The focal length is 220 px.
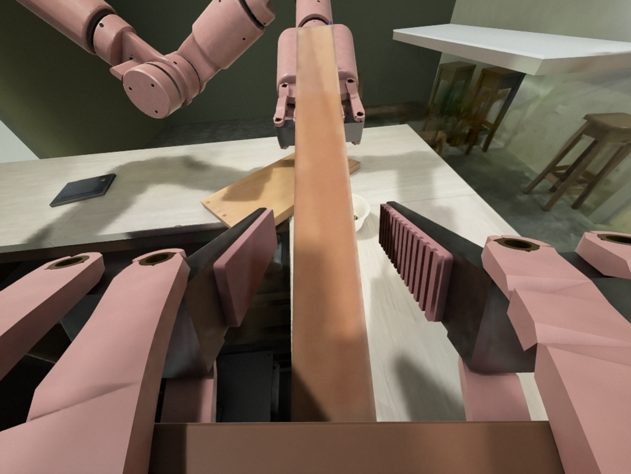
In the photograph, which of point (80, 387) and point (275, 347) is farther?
point (275, 347)

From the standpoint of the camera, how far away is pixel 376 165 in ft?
1.997

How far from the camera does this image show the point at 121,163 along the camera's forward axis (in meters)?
0.722

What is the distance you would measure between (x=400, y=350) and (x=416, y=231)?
0.275m

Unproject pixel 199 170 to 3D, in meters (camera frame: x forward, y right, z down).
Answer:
(0.653, -0.341, -0.194)

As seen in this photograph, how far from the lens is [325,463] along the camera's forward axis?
0.017 metres

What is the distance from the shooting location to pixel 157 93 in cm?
32.8

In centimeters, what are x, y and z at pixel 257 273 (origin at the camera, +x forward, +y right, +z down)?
(7.8, -2.0, 1.3)

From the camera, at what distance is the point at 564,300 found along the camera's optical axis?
0.026 m

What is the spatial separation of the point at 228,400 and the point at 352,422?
47.24 inches

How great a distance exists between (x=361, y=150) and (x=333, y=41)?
604 millimetres

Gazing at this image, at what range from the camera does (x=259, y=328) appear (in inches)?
39.99

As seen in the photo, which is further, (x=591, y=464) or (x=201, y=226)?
(x=201, y=226)

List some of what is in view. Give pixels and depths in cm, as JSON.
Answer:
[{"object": "wooden board", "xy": [319, 342], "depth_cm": 5.5}]

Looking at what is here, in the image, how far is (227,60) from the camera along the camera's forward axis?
0.371 m

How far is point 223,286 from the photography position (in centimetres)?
5.5

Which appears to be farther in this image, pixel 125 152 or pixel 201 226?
pixel 125 152

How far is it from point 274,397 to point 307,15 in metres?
1.331
